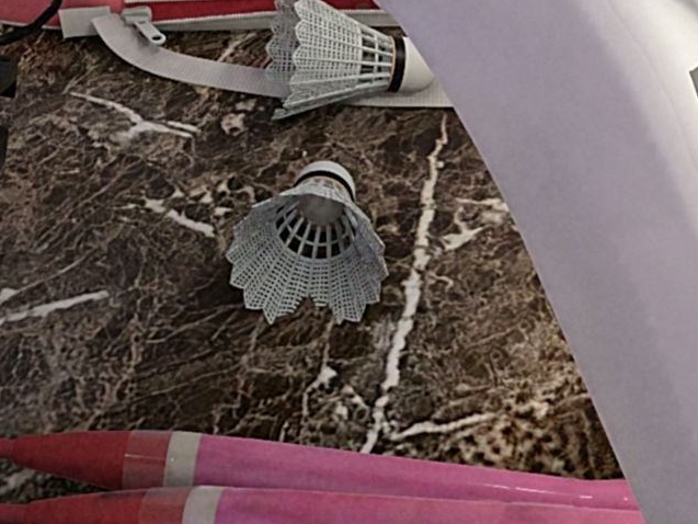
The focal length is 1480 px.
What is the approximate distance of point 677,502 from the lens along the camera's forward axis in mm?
248

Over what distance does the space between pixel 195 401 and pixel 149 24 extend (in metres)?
0.241

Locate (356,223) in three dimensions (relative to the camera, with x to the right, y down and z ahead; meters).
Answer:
(0.003, -0.016, 0.609)

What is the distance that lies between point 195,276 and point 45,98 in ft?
0.497

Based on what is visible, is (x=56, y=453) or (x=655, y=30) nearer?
(x=655, y=30)

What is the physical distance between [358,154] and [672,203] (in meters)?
0.462

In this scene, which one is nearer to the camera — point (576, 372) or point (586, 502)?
point (586, 502)

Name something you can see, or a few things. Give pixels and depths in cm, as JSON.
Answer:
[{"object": "white shuttlecock", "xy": [329, 182], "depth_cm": 61.6}]

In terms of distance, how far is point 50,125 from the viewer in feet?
2.274

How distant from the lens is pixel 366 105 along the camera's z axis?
2.300ft

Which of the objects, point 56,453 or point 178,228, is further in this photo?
point 178,228

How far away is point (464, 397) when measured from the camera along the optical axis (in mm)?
561

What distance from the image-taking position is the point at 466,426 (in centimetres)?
55.0

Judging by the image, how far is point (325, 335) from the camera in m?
0.587

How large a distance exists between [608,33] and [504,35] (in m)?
0.019

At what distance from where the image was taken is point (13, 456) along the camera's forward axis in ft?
1.640

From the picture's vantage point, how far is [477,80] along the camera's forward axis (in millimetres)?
232

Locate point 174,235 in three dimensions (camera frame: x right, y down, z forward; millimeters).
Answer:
(-74, -11, 634)
